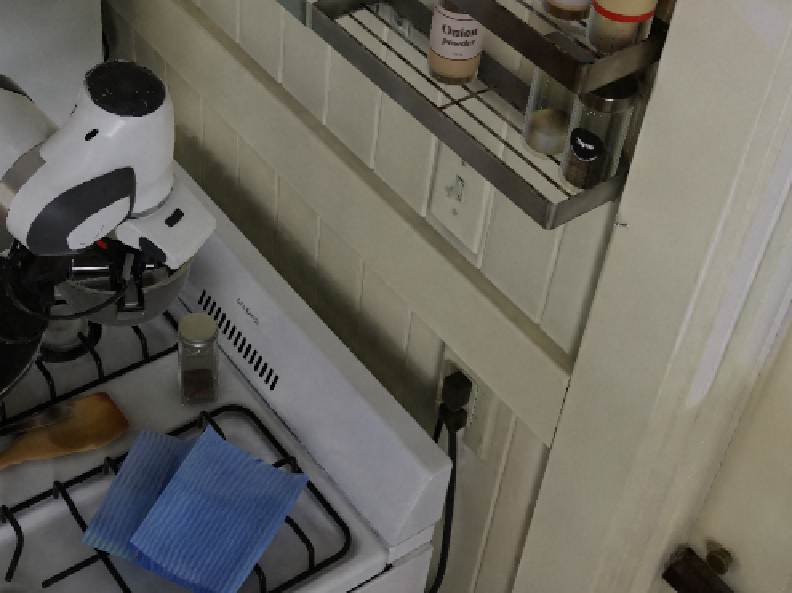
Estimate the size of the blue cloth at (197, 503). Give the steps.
True span ≈ 15.3 cm
Opposite edges: (160, 575), (229, 442)
Apparent span = √((229 − 160)² + (575 − 442)²) = 150 px
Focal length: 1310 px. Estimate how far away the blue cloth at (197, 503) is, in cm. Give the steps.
Depth = focal length × true span / apparent span = 1310 × 15.3 / 150 = 133.6 cm
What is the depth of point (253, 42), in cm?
141.9
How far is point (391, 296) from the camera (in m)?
1.385
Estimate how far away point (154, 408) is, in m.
1.433
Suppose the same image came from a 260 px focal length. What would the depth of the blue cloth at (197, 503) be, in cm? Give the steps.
Depth = focal length × true span / apparent span = 260 × 15.3 / 150 = 26.5 cm
